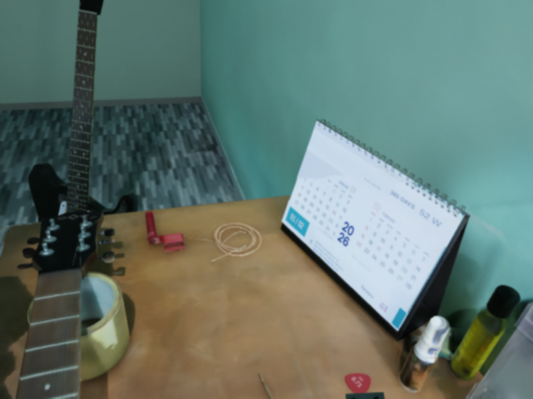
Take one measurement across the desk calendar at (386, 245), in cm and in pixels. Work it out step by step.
Real size ≈ 25.3 cm
Endpoints: (294, 186), (447, 284)
Size in pixels = sqrt((447 - 294)^2 + (284 - 186)^2) = 182 px
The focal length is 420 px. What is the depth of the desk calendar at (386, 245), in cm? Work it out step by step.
Distance from the camera = focal length * real size / size in pixels = 420 * 25.3 / 182 = 58.4 cm
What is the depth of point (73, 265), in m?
0.454
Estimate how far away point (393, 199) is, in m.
0.511
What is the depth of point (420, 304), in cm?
57.9
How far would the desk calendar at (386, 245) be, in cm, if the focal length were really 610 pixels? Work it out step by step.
Distance from the camera = focal length * real size / size in pixels = 610 * 25.3 / 182 = 84.8 cm
